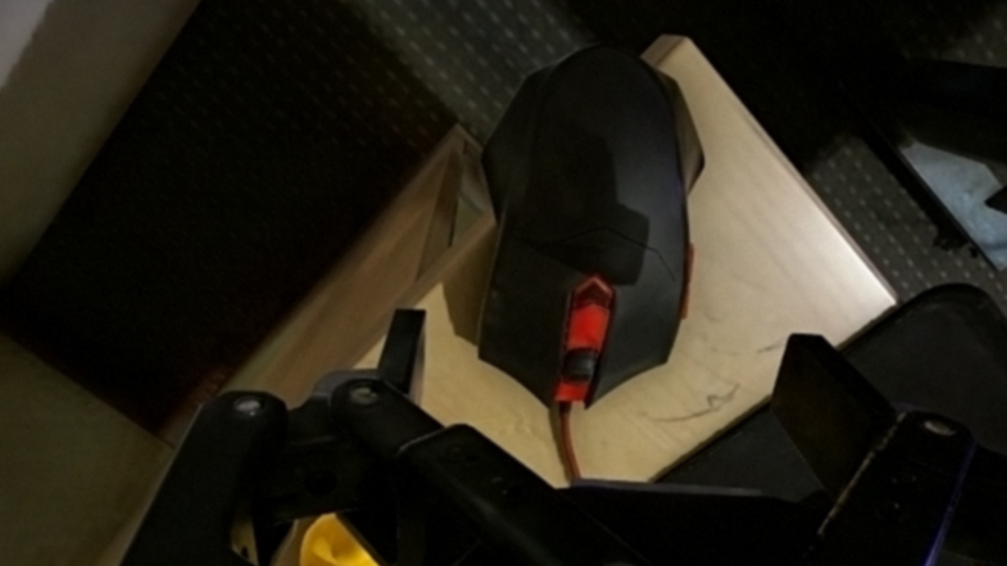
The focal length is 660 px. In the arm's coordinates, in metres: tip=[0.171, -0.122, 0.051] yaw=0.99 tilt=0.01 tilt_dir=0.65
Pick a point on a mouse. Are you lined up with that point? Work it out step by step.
Mouse: pixel (593, 216)
Going straight down, the gripper lands at: (580, 288)
Error right in the picture ≈ 0.000 m
Error up in the picture ≈ 0.023 m
Picture right, in the arm's axes = (cos(yaw), sin(yaw)) = (cos(0.99), sin(0.99)) = (0.549, 0.836)
Picture up, in the arm's axes = (-sin(yaw), cos(yaw)) = (-0.836, 0.549)
Move = error right * picture right + error up * picture up = 0.000 * (0.549, 0.836) + 0.023 * (-0.836, 0.549) = (-0.019, 0.013) m
New position = tip + move = (0.171, -0.122) + (-0.019, 0.013) = (0.152, -0.109) m
Distance to move = sqrt((-0.019)^2 + 0.013^2) = 0.023 m
Lined up (within 0.02 m)? 0.023 >= 0.02, so no
